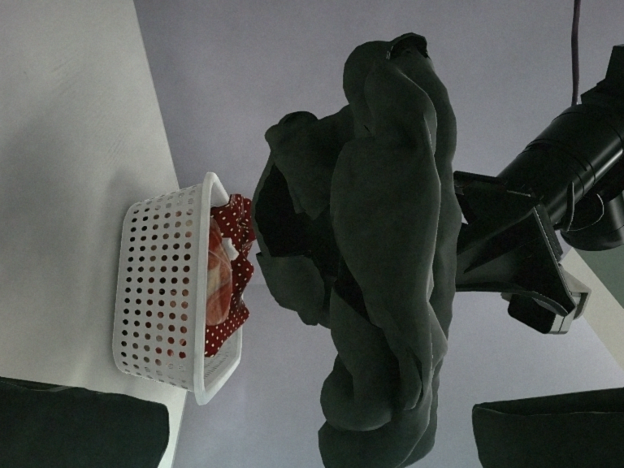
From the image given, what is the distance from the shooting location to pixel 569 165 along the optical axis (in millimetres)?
260

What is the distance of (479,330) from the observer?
83.9cm

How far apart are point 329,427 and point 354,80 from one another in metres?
0.183

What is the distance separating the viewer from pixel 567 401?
0.065 metres

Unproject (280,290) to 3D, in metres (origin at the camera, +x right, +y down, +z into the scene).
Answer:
(-0.030, 0.054, 0.338)

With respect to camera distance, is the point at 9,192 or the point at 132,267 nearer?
the point at 9,192

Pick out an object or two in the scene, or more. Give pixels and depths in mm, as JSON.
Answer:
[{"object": "dark green cloth", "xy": [344, 263], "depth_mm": 143}, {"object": "white plastic basket", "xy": [192, 367], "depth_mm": 370}]

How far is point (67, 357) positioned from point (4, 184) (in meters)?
0.158

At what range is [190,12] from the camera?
502mm

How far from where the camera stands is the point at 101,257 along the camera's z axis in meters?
0.368

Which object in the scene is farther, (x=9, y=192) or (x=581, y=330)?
(x=581, y=330)

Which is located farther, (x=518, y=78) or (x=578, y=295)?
(x=518, y=78)

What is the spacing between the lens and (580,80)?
0.613 m

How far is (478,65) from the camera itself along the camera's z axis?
0.582 meters

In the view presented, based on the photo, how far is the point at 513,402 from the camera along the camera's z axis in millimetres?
81

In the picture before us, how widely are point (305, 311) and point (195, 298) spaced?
13.4 centimetres

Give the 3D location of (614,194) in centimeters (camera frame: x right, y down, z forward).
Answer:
(24.4, -3.2, 28.7)

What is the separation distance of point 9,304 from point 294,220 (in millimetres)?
241
